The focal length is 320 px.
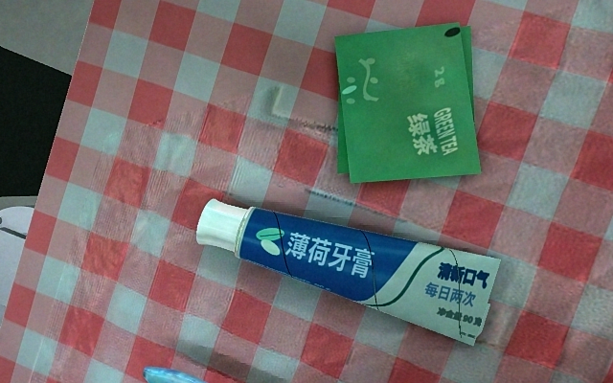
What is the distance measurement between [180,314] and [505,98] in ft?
0.89

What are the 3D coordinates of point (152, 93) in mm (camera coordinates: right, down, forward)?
(-115, -74, 241)

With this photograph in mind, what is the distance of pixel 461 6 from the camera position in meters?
0.21

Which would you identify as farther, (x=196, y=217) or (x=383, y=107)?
(x=196, y=217)

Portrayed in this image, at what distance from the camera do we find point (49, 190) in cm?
25.3

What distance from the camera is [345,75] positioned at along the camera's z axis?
0.21 m

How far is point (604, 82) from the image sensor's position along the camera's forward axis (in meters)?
0.20

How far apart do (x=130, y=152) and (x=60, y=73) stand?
18.5 cm

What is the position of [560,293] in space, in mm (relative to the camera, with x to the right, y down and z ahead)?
(163, 65, 206)

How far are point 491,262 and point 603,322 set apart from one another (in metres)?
0.08

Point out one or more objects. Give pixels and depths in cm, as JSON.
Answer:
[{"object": "green packet", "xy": [340, 161], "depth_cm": 21.7}]

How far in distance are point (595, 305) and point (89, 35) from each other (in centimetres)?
40.1

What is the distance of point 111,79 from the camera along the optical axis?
0.24m

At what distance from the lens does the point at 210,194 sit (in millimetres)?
236

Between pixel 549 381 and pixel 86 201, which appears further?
pixel 86 201

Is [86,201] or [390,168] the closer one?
[390,168]

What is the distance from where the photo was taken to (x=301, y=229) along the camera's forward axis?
0.658ft

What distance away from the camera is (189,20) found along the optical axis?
23.7 cm
